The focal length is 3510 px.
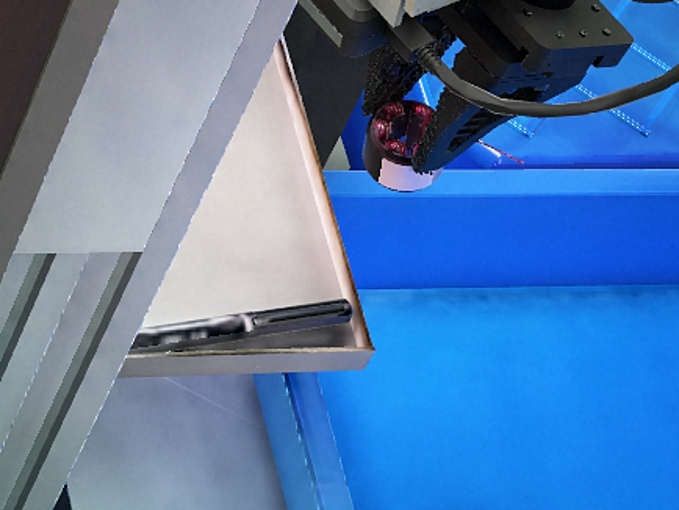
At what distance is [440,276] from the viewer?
170.8 centimetres

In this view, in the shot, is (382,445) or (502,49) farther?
(382,445)

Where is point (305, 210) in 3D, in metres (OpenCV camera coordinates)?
(-0.015, -0.020, 1.561)

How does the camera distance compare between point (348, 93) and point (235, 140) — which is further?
point (348, 93)

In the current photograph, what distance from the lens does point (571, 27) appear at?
143.9 cm

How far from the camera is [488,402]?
1.69 metres

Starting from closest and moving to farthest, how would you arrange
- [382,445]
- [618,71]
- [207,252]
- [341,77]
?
1. [207,252]
2. [382,445]
3. [341,77]
4. [618,71]

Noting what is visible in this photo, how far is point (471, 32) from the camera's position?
1.43 m

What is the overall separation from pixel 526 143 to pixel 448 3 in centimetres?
72.4

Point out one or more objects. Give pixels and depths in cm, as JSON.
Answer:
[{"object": "black pen", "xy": [262, 323], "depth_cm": 149.9}]

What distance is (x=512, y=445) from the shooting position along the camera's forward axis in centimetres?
167.6

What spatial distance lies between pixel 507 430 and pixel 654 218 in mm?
132

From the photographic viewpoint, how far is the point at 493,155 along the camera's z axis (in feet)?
6.91

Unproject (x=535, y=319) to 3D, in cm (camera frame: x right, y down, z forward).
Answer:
(9.7, 3.2, 172.6)

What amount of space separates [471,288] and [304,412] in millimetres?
191

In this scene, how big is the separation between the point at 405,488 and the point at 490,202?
0.14 m

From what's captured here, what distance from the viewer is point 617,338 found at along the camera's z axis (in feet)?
5.70

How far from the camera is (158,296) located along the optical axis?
4.945ft
